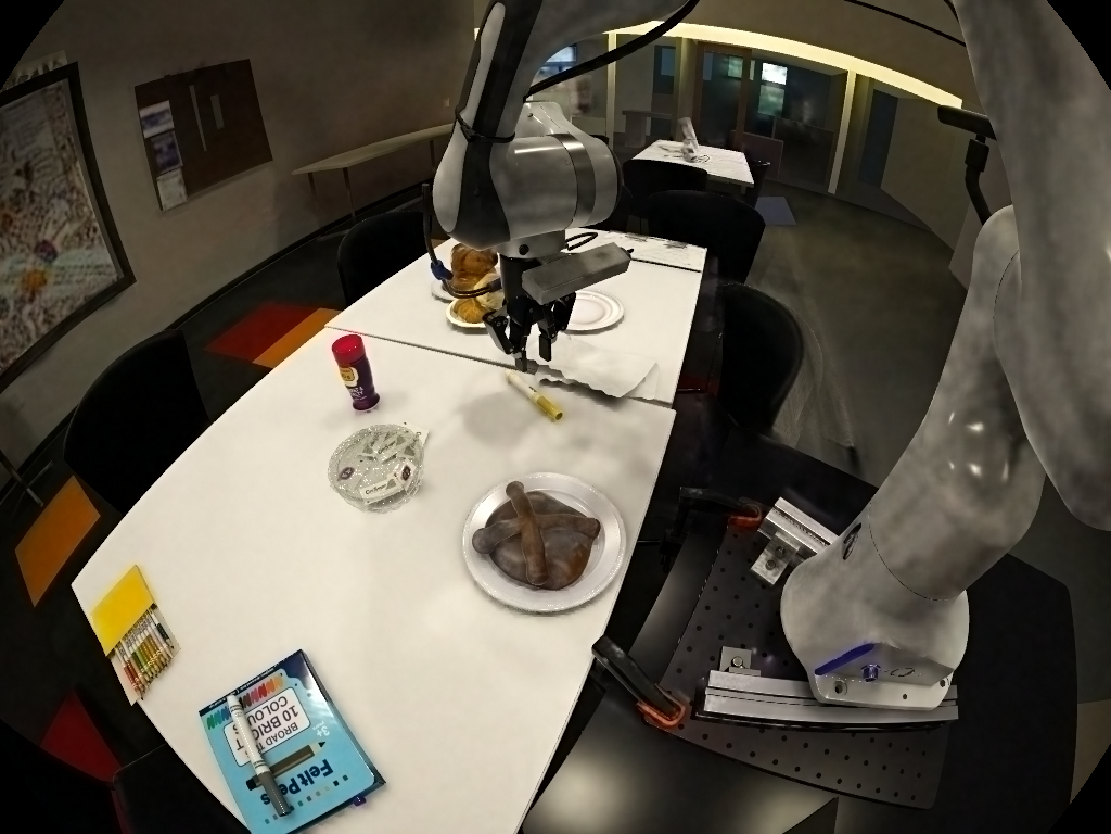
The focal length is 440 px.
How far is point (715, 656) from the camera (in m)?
0.372
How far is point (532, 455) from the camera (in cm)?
60.6
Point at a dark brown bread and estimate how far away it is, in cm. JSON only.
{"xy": [515, 535], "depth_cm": 47.5}
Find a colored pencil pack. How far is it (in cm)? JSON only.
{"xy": [123, 601], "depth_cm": 37.1}
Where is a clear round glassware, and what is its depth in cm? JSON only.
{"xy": [361, 476], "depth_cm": 48.5}
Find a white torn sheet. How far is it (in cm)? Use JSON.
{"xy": [640, 369], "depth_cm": 73.8}
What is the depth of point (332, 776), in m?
0.278
